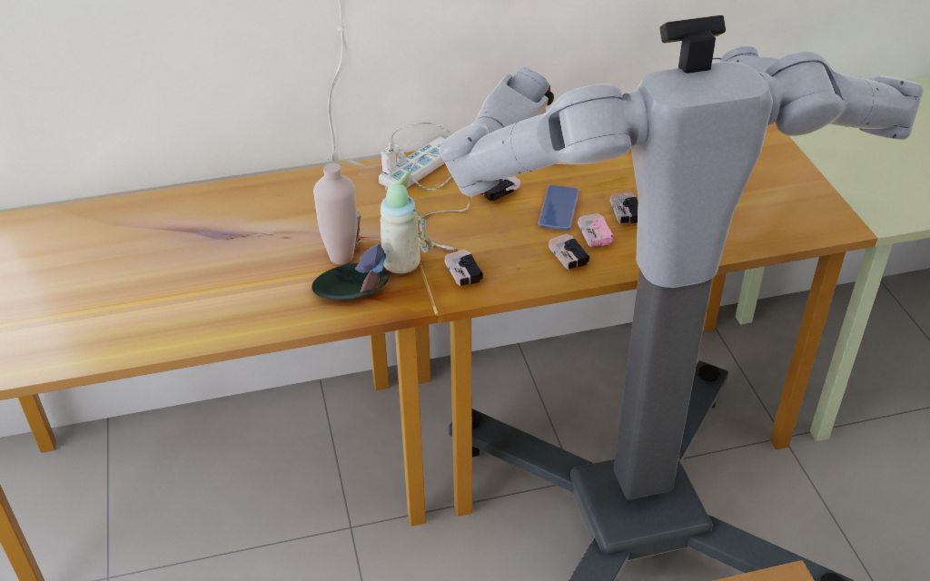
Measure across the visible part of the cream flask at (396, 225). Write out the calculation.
Physical size ≈ 9.6 cm
Edges: (380, 230), (422, 217)
Size in pixels = sqrt((422 - 380)^2 + (230 - 217)^2) = 44 px
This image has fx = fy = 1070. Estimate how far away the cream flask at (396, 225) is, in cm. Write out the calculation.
Distance from the camera = focal length * physical size / size in pixels = 1070 * 9.6 / 44 = 233.5 cm
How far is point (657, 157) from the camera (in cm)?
185.8
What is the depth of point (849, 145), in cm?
267.9
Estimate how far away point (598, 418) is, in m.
3.004
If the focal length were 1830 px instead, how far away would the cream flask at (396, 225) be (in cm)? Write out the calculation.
Distance from the camera = focal length * physical size / size in pixels = 1830 * 9.6 / 44 = 399.3 cm
